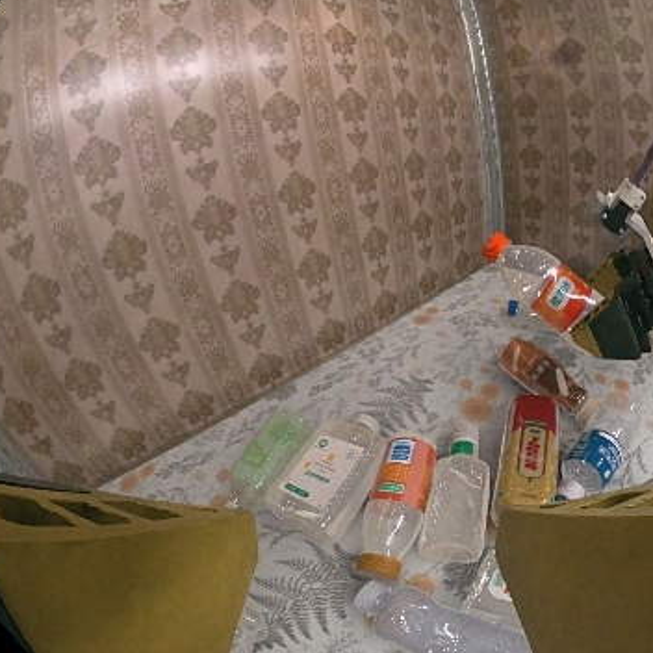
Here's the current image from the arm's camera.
closer to viewer pixel column 624, row 531 vs pixel column 631, row 299 = pixel column 624, row 531
pixel column 351, row 327 vs pixel column 390, row 470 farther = pixel column 351, row 327
pixel column 49, row 141/pixel column 373, row 320 farther from lens = pixel column 373, row 320
pixel column 275, row 179 depth (from camera) = 18.5 inches
range pixel column 275, row 179 to pixel column 49, row 141 = 13.7 inches
pixel column 351, row 327 to pixel column 373, row 320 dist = 2.3 inches
